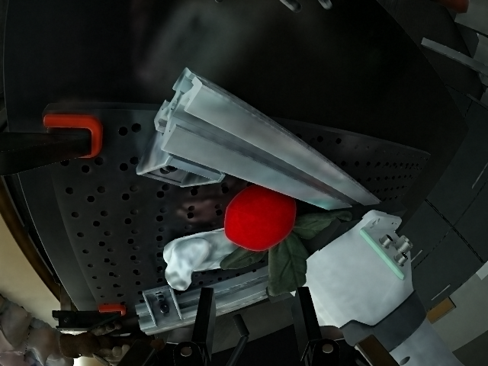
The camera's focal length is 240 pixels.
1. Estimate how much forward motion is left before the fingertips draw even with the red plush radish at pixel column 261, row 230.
6.1 centimeters
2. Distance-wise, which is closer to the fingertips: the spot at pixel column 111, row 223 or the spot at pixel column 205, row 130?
the spot at pixel column 205, row 130
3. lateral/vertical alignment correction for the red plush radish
right: 0.8 centimeters, up: 0.9 centimeters
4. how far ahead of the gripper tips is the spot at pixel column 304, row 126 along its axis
10.7 centimeters
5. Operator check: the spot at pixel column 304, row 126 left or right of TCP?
right
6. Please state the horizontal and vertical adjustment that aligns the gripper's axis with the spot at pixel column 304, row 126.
right: 4.7 centimeters, up: 8.4 centimeters
